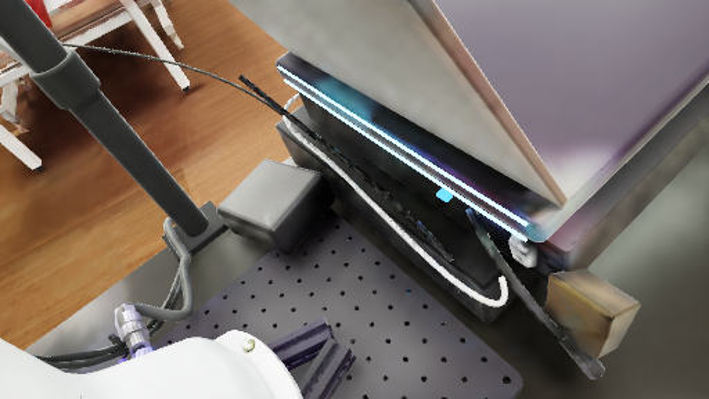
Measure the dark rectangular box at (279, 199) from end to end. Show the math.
Physical size ≈ 11.1 cm
Opposite edges: (247, 238), (305, 169)
Size in the image = √((305 - 247)² + (238 - 169)²) = 90 px
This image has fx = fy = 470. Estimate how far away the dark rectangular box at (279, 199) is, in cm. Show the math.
Depth = focal length × physical size / size in the image = 470 × 11.1 / 90 = 58.0 cm
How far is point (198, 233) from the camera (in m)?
0.621
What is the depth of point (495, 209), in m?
0.351
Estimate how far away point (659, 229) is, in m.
0.474
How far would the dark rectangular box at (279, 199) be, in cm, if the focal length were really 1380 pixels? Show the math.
Depth = focal length × physical size / size in the image = 1380 × 11.1 / 90 = 170.2 cm
